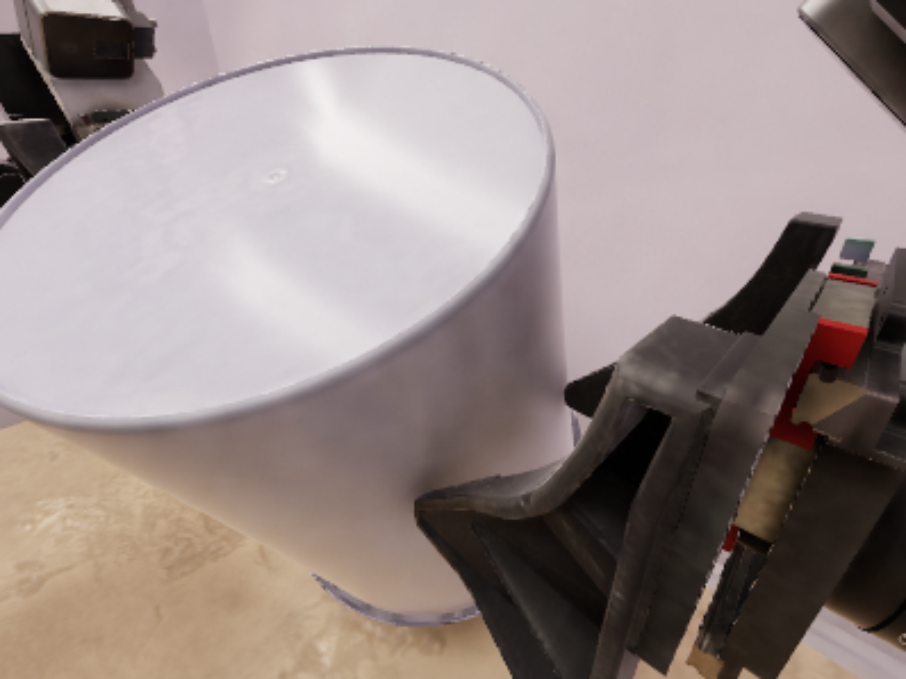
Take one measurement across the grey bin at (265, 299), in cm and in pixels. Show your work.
Real span ≈ 19.3 cm
Edges: (183, 503), (443, 52)
Span in pixels = √((443 − 183)² + (503 − 52)²) = 521 px
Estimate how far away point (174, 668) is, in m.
0.31
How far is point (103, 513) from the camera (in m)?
0.42
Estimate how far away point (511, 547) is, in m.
0.11
